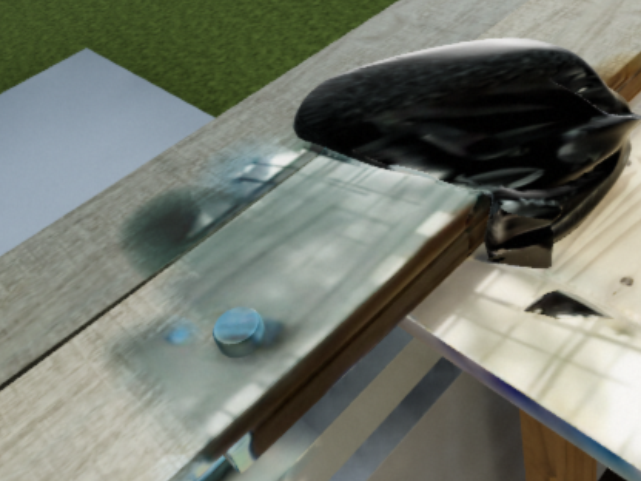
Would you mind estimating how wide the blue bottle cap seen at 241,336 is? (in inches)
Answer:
The blue bottle cap seen at 241,336 is roughly 1.2 inches across.
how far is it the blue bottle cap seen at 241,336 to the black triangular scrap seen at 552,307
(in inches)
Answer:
The vector from the blue bottle cap seen at 241,336 to the black triangular scrap seen at 552,307 has a length of 8.0 inches.
